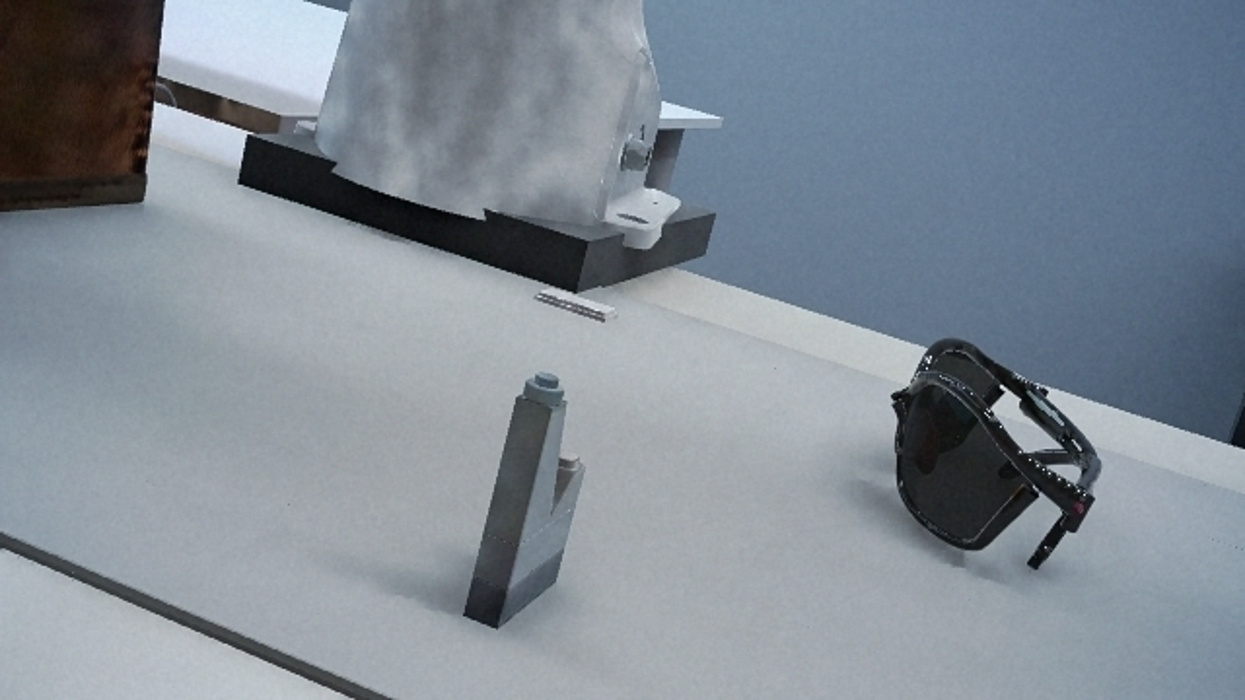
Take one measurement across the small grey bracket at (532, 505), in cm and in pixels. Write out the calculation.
True size: about 5.1 cm
Endpoints: (502, 625), (562, 387)
Apparent size = sqrt((562 - 502)^2 + (625 - 387)^2) = 245 px
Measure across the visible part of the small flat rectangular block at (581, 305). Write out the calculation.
True size: about 3.4 cm
Endpoints: (539, 292), (618, 318)
Apparent size = sqrt((618 - 539)^2 + (318 - 292)^2) = 83 px
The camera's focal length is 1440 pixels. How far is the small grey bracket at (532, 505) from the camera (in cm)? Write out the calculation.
Distance = focal length * true size / apparent size = 1440 * 5.1 / 245 = 30.0 cm
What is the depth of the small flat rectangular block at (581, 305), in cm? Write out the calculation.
Distance = focal length * true size / apparent size = 1440 * 3.4 / 83 = 59.0 cm
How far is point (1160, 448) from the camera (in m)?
0.621
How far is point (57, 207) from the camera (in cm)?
52.3
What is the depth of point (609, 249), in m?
0.634
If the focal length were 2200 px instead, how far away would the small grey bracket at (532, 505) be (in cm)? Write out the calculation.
Distance = focal length * true size / apparent size = 2200 * 5.1 / 245 = 45.8 cm
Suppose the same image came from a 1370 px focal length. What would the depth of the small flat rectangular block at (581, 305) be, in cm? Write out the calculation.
Distance = focal length * true size / apparent size = 1370 * 3.4 / 83 = 56.1 cm
